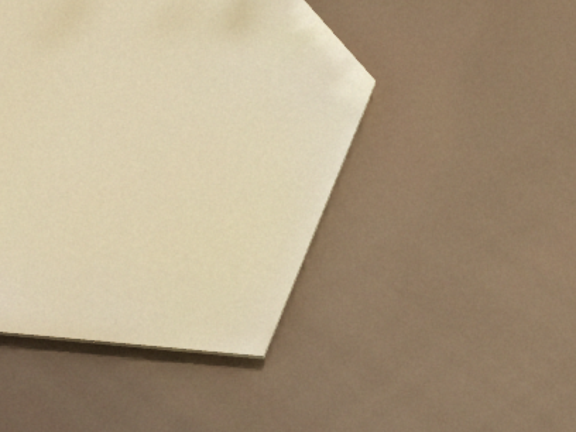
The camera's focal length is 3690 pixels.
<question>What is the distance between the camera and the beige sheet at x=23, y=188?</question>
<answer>0.490 metres</answer>
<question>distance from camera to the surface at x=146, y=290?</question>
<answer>0.475 metres</answer>
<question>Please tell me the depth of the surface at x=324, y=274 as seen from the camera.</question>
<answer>0.479 metres</answer>
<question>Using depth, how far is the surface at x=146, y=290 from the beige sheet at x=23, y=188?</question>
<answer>0.026 metres</answer>
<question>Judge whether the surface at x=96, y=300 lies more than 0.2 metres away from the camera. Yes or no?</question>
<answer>yes</answer>
